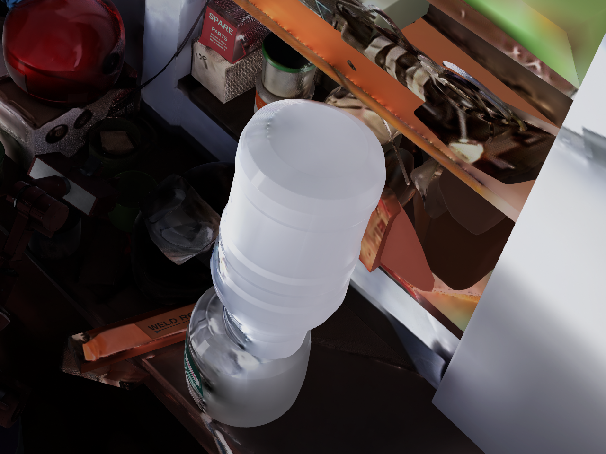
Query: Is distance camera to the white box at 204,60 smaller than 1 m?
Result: No.
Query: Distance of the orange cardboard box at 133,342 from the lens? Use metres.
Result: 2.16 m.
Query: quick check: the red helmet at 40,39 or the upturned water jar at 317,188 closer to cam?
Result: The upturned water jar.
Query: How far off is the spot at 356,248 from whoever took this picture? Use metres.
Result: 1.80 m.
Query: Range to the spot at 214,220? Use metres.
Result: 2.15 m.
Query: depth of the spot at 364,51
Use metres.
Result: 1.97 m.
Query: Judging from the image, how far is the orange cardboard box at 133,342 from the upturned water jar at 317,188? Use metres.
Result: 0.68 m.
